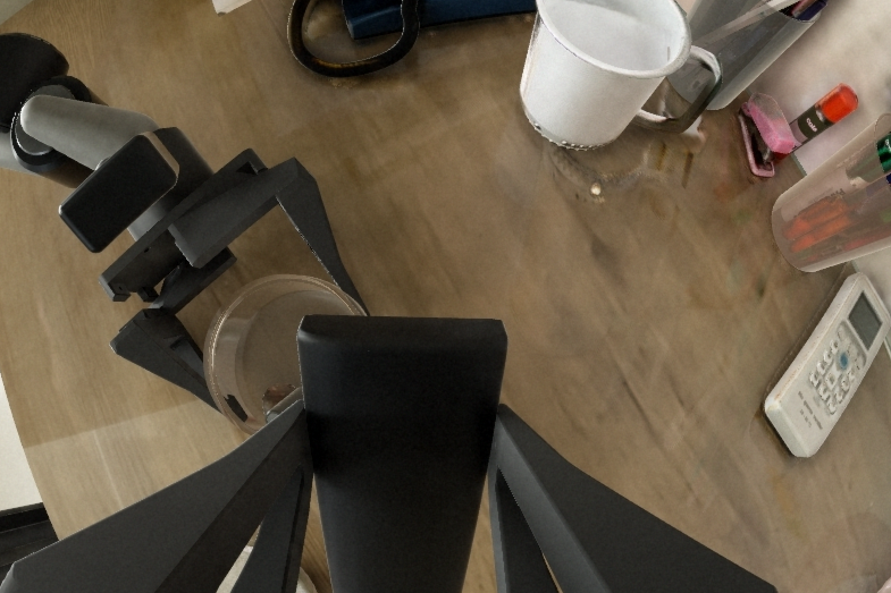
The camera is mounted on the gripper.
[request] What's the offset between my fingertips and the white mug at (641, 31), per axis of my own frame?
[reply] 137 millimeters right, 101 millimeters up and 211 millimeters forward
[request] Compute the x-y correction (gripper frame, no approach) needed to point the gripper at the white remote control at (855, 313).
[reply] 314 millimeters right and 54 millimeters down
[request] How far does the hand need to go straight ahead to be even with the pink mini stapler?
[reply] 220 millimeters
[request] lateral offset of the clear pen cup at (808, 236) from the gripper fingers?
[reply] 255 millimeters right
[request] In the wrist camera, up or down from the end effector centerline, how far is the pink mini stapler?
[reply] 59 millimeters up
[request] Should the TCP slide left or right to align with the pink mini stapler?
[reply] Right
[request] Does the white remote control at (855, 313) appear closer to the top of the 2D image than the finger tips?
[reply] Yes
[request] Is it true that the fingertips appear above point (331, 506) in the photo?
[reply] Yes
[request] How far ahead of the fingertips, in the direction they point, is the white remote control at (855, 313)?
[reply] 143 millimeters
